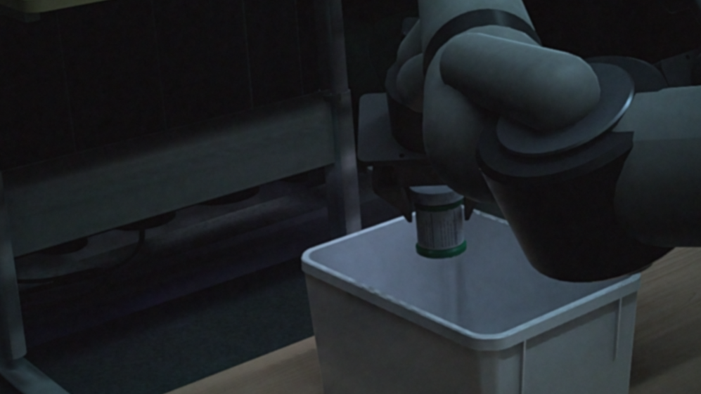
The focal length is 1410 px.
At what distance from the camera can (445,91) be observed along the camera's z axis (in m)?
0.67

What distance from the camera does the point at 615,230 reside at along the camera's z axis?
58.8 centimetres

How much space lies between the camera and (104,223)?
2.57 metres

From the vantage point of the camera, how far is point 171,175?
2.63 meters

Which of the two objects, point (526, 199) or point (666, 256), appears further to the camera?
point (666, 256)

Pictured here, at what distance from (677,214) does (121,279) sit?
243.7 cm

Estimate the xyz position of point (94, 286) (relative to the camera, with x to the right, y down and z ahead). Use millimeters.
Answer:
(-529, 185, 2906)

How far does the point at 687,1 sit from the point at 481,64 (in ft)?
1.65

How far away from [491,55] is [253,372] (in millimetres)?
680

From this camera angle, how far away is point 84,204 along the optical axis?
2542 millimetres

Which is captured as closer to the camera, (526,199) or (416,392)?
(526,199)

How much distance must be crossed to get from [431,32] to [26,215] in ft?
6.08

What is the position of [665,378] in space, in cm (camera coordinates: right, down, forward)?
(26.9, 15.5, 119.8)

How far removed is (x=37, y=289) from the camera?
2.87 m

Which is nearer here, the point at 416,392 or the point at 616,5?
the point at 416,392

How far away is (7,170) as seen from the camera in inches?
96.49

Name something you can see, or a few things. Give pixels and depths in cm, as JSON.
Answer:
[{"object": "small jar", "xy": [437, 231], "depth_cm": 104.9}]

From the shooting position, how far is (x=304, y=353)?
1.28 m
